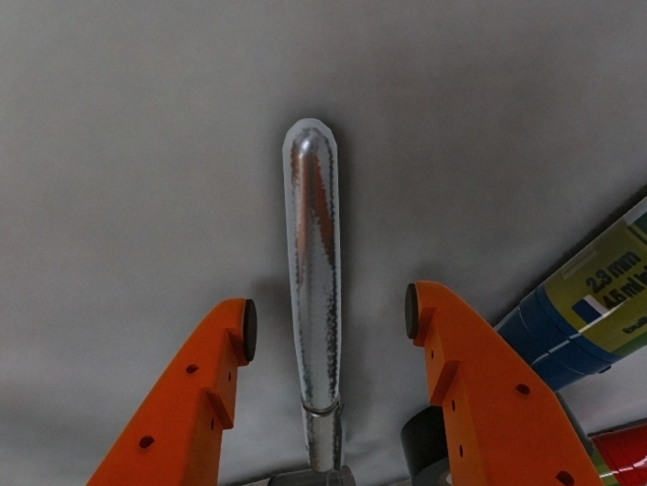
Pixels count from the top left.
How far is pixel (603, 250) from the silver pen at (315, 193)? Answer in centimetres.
5.7 cm
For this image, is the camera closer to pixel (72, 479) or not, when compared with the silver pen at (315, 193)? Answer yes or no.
no
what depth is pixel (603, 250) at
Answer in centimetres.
6.9 cm
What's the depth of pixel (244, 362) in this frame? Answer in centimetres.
6.4 cm
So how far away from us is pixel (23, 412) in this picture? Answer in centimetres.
10.6 cm
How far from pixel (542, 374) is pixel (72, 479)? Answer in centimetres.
17.6 cm
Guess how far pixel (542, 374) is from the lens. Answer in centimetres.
7.9 cm
